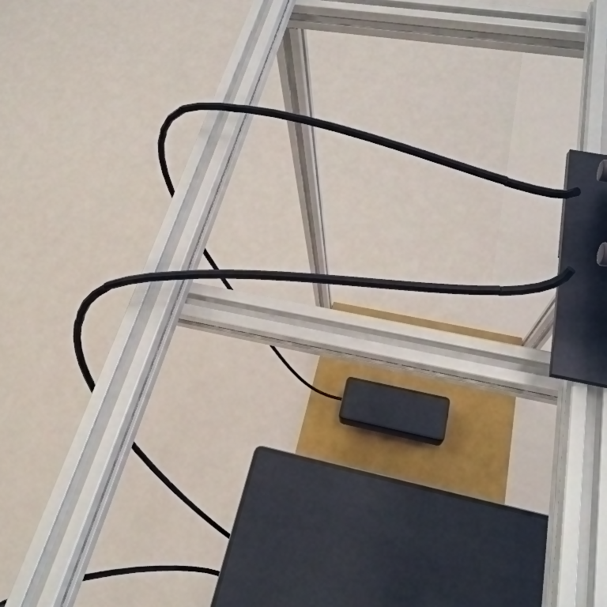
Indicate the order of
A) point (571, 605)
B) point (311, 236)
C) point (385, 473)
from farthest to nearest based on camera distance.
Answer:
point (385, 473)
point (311, 236)
point (571, 605)

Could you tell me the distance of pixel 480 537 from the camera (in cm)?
44.7

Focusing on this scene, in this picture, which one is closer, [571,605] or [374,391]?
[571,605]

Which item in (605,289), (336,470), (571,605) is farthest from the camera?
(336,470)

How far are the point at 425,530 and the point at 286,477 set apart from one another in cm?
11.7

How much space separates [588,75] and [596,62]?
0.056ft

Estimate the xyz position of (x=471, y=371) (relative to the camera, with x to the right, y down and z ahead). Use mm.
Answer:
(81, 33, 280)

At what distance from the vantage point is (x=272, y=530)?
0.462 metres

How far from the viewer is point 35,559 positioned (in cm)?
24.1

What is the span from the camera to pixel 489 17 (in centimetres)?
38.0

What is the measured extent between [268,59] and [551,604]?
13.07 inches

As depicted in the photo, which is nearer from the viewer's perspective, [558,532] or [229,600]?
[558,532]

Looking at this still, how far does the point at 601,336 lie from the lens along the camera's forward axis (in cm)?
25.5

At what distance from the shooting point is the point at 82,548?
0.256 meters

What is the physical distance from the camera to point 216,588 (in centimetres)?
44.9

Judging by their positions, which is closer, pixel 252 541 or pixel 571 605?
pixel 571 605

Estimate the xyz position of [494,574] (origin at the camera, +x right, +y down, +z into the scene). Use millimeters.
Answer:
(143, 204, 435)

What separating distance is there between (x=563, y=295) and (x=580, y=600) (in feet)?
0.411

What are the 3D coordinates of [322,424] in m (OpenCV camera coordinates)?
(0.026, 0.166, 0.798)

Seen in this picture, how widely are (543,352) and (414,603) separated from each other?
25.2 cm

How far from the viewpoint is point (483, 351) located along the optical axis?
0.284 meters

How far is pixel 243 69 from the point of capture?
1.180 ft

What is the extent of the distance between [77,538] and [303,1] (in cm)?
35.8
